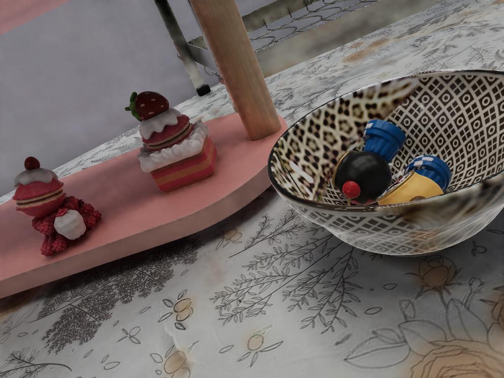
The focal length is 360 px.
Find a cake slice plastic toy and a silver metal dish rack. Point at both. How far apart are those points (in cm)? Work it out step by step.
Cake slice plastic toy: pixel (176, 133), depth ≈ 26.1 cm
Silver metal dish rack: pixel (358, 20), depth ≈ 38.5 cm
Offset across the image ≈ 21.7 cm
Depth offset = 38.5 - 26.1 = 12.4 cm
Distance = sqrt(offset across the image^2 + depth offset^2) = sqrt(21.7^2 + 12.4^2) = 25.0 cm
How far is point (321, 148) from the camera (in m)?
0.220
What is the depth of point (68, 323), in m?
0.244
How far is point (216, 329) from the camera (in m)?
0.191
